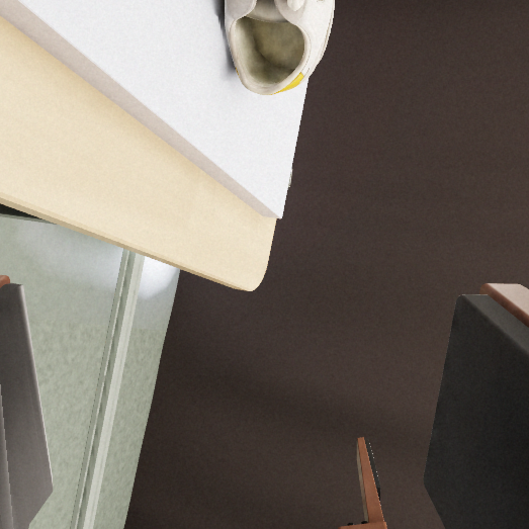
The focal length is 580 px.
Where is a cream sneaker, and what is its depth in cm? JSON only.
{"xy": [267, 6], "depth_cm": 34.9}
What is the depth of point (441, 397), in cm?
6.7
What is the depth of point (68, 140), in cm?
28.7
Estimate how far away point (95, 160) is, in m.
0.309
